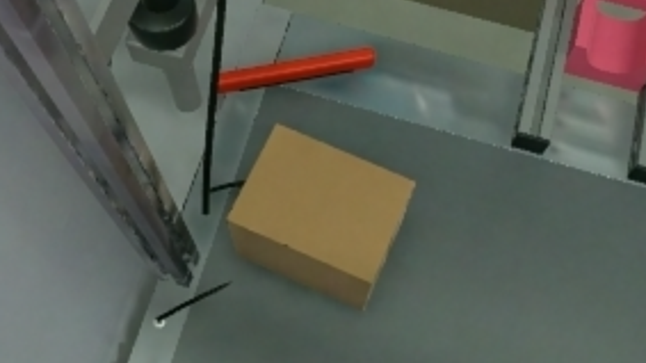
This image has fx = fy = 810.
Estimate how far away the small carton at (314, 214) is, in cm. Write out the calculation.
Real size ≈ 11.7 cm
Endpoints: (244, 184), (389, 246)
Apparent size = √((389 - 244)² + (246 - 184)²) = 158 px
Depth = focal length · real size / apparent size = 810 · 11.7 / 158 = 60.0 cm
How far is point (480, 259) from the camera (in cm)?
68.9
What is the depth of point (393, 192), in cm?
60.3
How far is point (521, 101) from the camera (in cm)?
74.3
